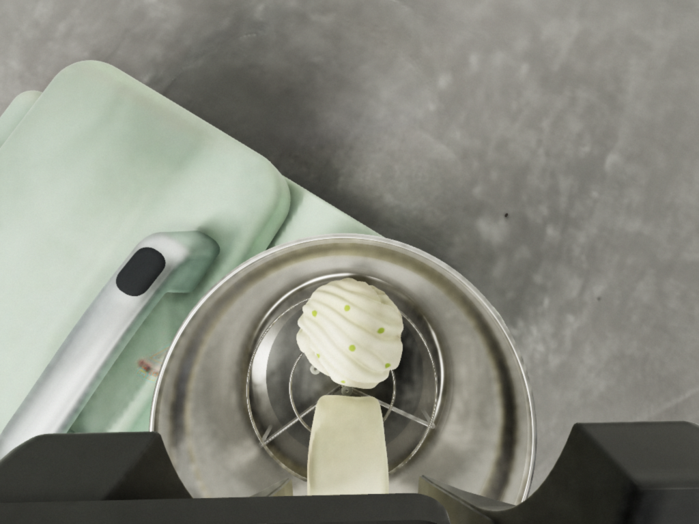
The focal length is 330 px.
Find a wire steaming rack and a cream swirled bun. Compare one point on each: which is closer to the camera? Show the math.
Wire steaming rack: at (261, 443), depth ≈ 18.3 cm
Cream swirled bun: at (368, 339), depth ≈ 15.7 cm
Compare the depths: 15.7 < 18.3
Closer: cream swirled bun
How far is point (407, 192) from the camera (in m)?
0.290
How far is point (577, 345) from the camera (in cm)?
27.7
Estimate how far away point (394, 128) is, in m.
0.295
